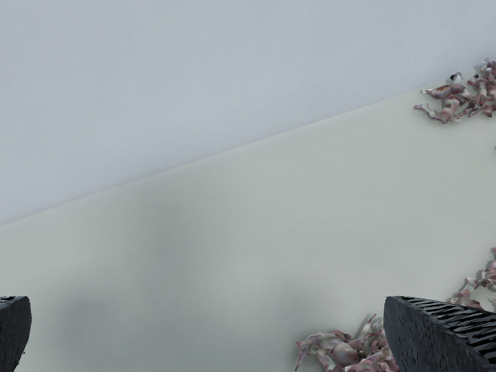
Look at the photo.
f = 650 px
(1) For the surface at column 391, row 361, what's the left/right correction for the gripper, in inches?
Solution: Estimate: 4.2 in right.
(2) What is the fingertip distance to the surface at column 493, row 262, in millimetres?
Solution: Estimated at 322 mm.
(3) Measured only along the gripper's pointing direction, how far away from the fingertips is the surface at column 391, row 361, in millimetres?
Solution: Estimated 167 mm.
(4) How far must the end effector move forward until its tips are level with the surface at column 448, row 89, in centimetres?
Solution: About 38.9 cm along the axis.
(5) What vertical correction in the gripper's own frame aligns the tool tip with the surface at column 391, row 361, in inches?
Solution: Go 4.3 in down.
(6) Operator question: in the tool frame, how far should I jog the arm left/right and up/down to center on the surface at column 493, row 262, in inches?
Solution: It's 7.7 in right and 3.0 in down.
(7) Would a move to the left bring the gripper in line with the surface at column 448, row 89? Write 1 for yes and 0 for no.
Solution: 0
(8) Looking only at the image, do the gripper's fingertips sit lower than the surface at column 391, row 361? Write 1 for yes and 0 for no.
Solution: 0.
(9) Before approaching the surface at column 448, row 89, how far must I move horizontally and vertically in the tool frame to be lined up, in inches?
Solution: Move 8.2 in right and 1.2 in up.
